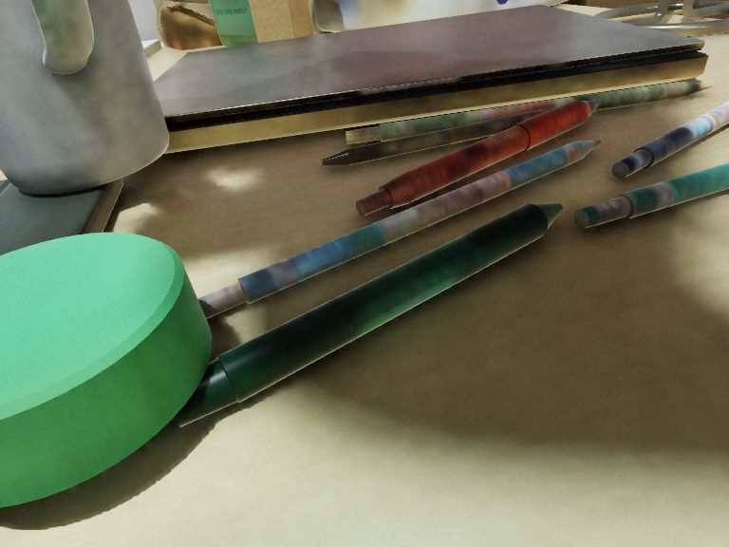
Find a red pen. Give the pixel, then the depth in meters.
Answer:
(484,153), 0.191 meters

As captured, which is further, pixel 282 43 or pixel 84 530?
pixel 282 43

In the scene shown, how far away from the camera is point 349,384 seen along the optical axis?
0.108m

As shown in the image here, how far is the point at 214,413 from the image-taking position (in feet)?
0.345

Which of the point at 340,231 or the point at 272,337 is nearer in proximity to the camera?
the point at 272,337

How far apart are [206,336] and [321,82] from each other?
0.214 m

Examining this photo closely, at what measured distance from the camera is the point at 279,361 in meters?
0.105

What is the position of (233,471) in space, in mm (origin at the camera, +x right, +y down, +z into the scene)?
(-27, 41, 93)

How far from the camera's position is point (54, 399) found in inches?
2.83

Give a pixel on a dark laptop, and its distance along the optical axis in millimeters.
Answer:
[415,75], 262 millimeters

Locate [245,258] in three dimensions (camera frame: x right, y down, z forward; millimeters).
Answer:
(-42, -5, 160)

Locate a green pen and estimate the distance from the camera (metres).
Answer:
(268, 360), 0.104 metres

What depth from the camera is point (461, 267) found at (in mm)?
128

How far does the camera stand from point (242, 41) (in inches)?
22.44

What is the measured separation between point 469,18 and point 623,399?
410 millimetres

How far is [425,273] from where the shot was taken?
12.3cm

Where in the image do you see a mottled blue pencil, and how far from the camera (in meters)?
(398, 224), 0.154 meters

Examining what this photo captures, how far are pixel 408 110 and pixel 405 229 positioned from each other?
12.5 centimetres

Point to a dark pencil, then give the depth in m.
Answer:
[508, 121], 0.228 m

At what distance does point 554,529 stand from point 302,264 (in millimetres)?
94

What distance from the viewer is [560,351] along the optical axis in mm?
109

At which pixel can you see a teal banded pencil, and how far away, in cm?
(684, 192), 15.3 cm

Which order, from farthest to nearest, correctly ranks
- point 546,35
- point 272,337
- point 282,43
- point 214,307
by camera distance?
point 282,43, point 546,35, point 214,307, point 272,337
